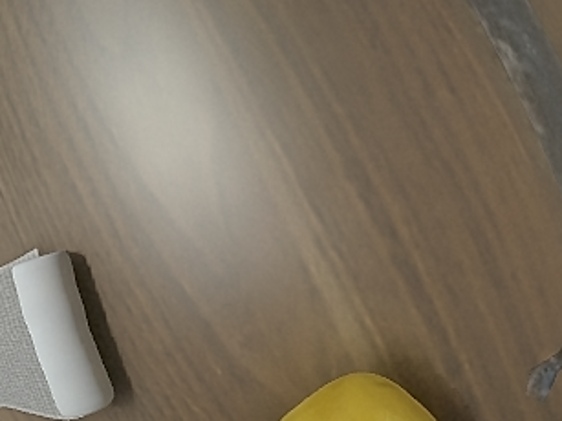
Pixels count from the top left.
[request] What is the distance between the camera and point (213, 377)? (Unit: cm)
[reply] 12.8cm
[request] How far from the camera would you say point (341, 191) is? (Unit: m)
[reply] 0.122m
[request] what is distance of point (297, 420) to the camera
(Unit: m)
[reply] 0.092m
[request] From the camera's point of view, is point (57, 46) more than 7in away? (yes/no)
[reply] no
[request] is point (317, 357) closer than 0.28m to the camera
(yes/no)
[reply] yes
